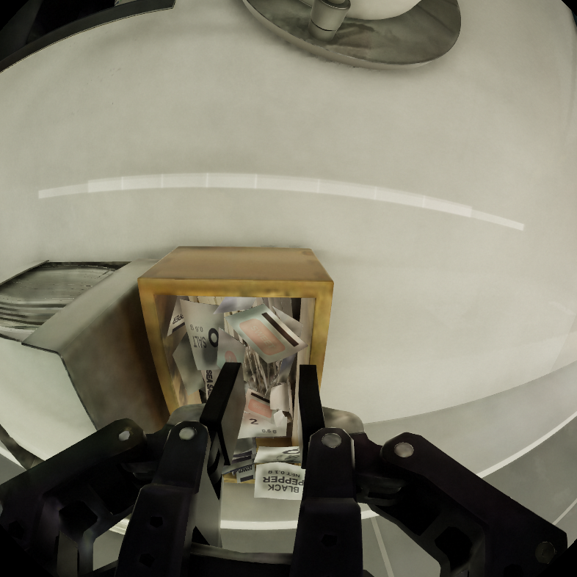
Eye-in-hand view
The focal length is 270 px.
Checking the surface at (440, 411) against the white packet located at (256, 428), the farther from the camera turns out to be the surface at (440, 411).
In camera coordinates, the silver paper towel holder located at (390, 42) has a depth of 4.1 inches.
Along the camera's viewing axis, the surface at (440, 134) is 5.7 inches out.
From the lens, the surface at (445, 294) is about 7.7 inches away.
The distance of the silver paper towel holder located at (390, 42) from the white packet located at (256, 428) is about 10.3 inches.
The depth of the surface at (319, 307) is 4.7 inches.
